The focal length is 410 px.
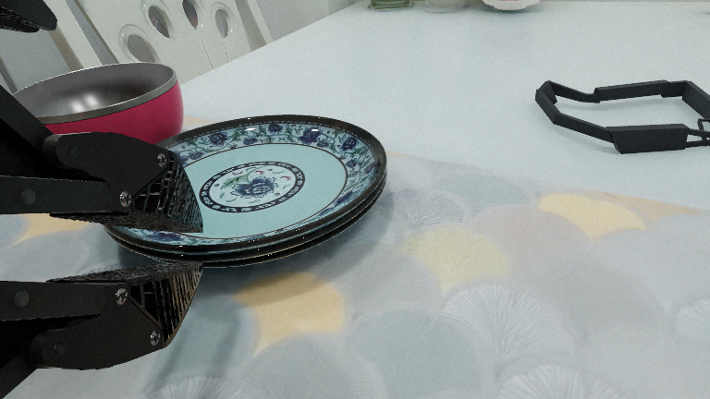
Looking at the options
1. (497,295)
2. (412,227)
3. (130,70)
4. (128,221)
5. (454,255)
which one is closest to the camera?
(128,221)

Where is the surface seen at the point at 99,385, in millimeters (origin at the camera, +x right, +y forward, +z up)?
(-112, 179, -81)

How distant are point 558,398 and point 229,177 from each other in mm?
229

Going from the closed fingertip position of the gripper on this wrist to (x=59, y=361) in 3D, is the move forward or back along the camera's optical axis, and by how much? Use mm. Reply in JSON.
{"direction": "back", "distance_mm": 96}

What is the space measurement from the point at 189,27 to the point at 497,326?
0.685 metres

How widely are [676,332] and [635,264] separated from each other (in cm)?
4.4

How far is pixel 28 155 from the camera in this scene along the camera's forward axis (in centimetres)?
10.2

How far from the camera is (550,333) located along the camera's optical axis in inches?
7.35

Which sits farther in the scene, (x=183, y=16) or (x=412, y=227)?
(x=183, y=16)

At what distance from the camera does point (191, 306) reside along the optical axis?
0.214m

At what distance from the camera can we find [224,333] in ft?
0.649

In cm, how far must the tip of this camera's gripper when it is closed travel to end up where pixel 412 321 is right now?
11.0

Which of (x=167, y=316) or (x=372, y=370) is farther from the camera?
(x=372, y=370)

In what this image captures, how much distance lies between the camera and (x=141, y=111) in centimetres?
29.8

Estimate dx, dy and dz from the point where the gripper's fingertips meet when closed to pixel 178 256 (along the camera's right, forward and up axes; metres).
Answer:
(-0.008, 0.002, -0.005)

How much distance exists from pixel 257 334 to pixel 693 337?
0.643 feet

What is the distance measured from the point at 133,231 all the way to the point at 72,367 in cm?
12.6

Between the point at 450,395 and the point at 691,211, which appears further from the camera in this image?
the point at 691,211

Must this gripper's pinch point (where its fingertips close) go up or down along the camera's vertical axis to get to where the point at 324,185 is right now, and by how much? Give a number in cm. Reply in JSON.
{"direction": "up", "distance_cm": 3.2}

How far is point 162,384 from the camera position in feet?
0.583

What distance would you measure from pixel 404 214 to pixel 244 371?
13.5 centimetres

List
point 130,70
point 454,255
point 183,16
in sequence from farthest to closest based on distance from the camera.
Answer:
1. point 183,16
2. point 130,70
3. point 454,255

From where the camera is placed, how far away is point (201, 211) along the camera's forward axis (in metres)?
0.250

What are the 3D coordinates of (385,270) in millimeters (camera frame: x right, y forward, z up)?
(17, 226, -39)

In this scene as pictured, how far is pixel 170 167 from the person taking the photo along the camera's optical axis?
0.503ft

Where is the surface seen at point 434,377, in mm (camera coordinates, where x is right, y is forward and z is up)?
(34, 173, -75)

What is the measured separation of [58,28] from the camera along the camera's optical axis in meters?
0.510
